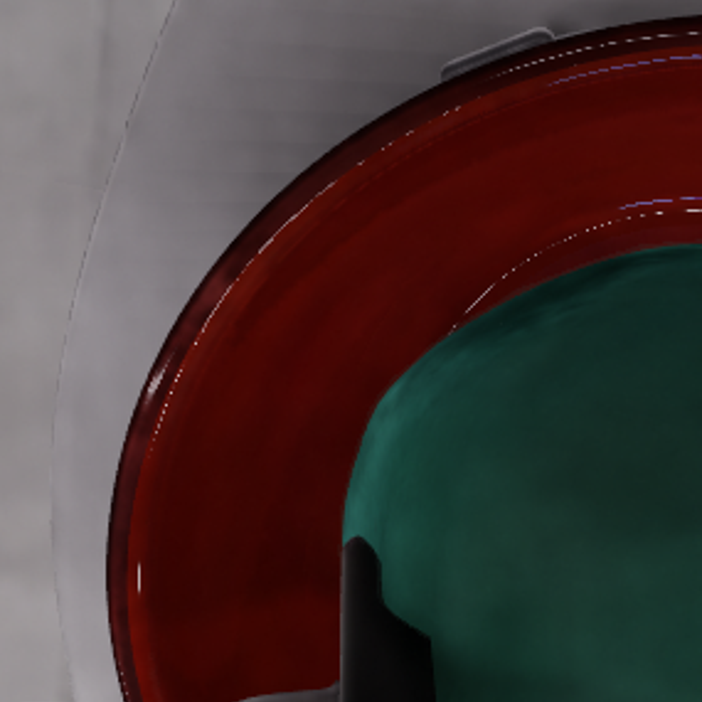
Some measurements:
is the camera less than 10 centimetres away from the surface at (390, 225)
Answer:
nope
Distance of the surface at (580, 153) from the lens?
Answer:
23.8 centimetres
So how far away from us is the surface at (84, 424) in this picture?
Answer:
30.8 centimetres
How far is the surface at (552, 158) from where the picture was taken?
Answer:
23.8 centimetres
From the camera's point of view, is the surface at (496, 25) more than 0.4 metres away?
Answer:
nope
